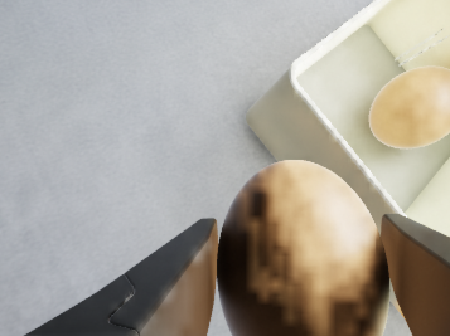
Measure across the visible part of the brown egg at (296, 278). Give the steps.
Real size ≈ 4.0 cm
Opposite edges: (217, 278), (389, 278)
Size in pixels = 389 - 217 = 172 px
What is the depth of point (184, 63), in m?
0.220
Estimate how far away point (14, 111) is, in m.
0.187
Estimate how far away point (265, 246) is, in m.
0.086
